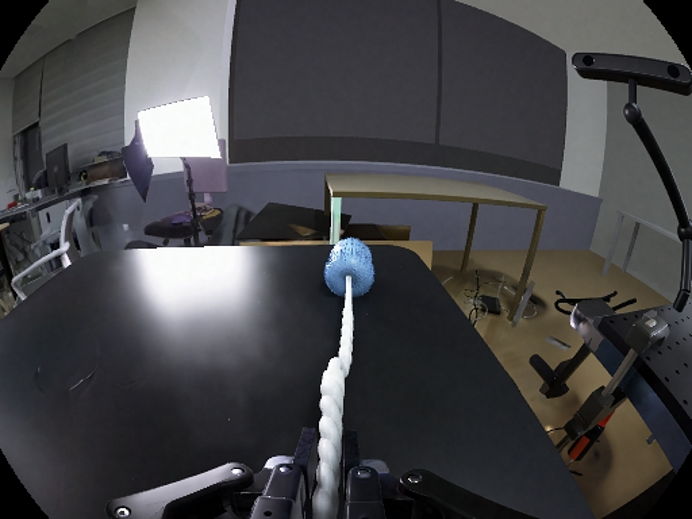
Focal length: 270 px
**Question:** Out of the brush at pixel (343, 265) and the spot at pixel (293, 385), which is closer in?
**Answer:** That would be the spot at pixel (293, 385).

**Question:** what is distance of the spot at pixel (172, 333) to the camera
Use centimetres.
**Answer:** Somewhere near 23.2 cm.

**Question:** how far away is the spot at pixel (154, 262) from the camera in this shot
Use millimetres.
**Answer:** The spot at pixel (154, 262) sits about 378 mm away.

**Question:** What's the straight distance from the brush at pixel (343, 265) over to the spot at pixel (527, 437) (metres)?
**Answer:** Close to 0.242 m.

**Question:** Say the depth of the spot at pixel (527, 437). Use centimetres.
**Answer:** It's about 13.6 cm away.

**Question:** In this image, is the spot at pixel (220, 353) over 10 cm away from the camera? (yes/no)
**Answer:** Yes

